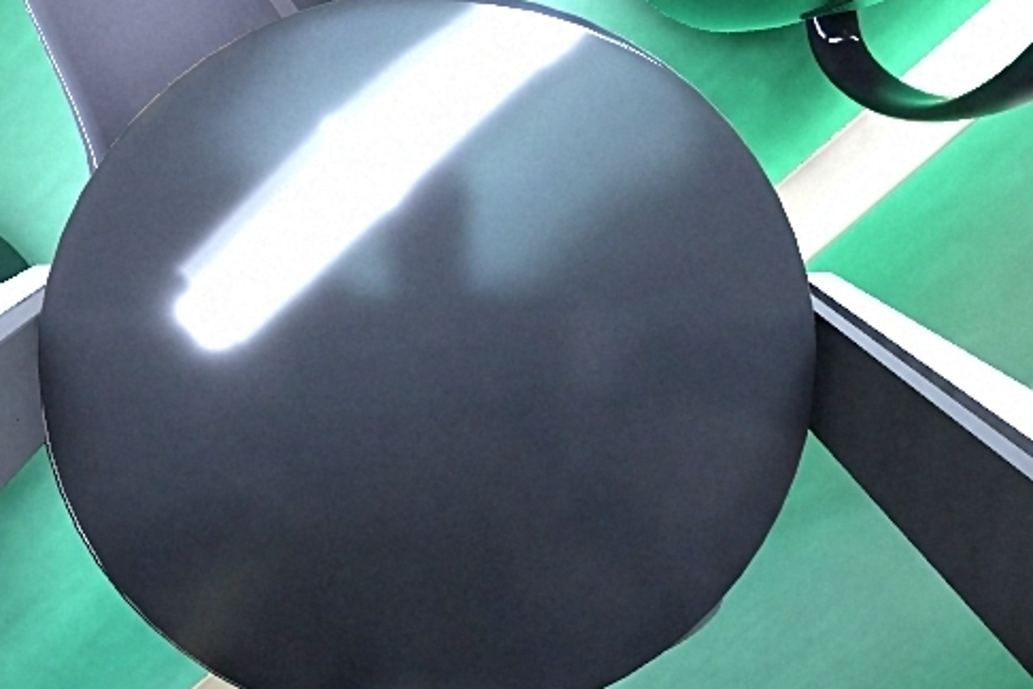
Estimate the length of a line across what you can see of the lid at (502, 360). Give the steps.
True size ~ 7.6 cm
Opposite edges: (38, 360), (816, 360)
Size in pixels = 816 - 38 = 778 px
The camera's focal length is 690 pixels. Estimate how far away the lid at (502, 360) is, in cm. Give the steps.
Distance = focal length * true size / size in pixels = 690 * 7.6 / 778 = 6.7 cm
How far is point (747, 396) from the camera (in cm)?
6.9
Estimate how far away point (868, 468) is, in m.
0.062
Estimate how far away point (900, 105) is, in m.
0.201
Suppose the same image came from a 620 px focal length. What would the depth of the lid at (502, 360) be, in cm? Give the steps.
Distance = focal length * true size / size in pixels = 620 * 7.6 / 778 = 6.1 cm
